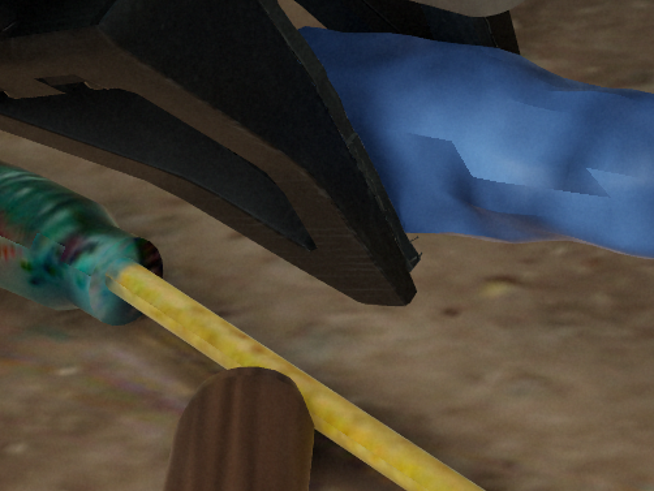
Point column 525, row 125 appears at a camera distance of 37.5 cm.
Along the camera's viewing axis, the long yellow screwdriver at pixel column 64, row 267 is 84.5 cm out.
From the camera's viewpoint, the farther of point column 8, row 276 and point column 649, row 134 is point column 8, row 276.
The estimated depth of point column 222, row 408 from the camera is 75.3 cm.
